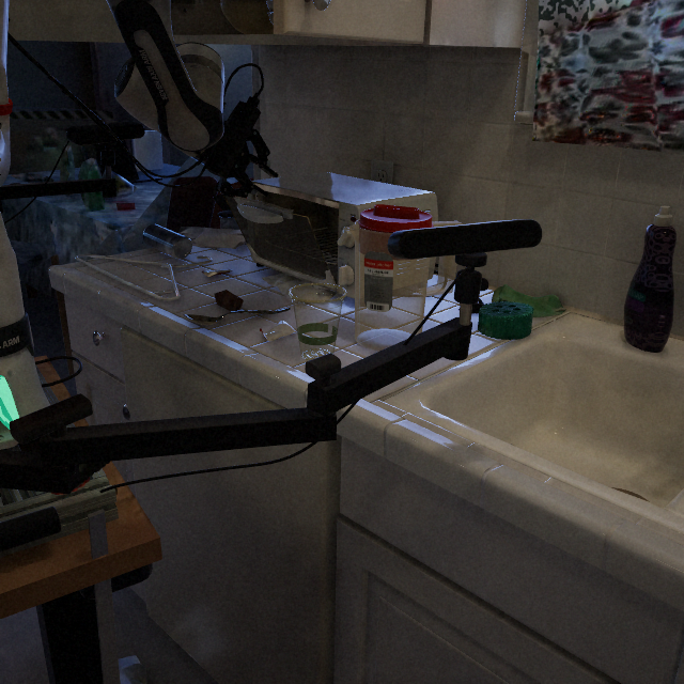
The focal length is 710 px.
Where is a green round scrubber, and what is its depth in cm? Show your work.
Position in the image: (494, 322)
Edge pixels: (478, 320), (531, 320)
Size in the image = 531 − 478 = 53 px
Actual size ≈ 9.2 cm
Distance = focal length × actual size / size in the image = 710 × 9.2 / 53 = 123.2 cm
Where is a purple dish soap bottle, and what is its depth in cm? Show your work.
Position in the image: (648, 313)
Edge pixels: (645, 351), (655, 225)
Size in the image = √((655 − 645)² + (351 − 225)²) = 126 px
Actual size ≈ 21.3 cm
Distance = focal length × actual size / size in the image = 710 × 21.3 / 126 = 120.0 cm
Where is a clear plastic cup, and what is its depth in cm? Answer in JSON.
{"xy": [321, 339], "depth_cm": 112.8}
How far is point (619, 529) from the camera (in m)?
0.755
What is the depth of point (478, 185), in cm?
148.5
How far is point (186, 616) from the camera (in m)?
1.542
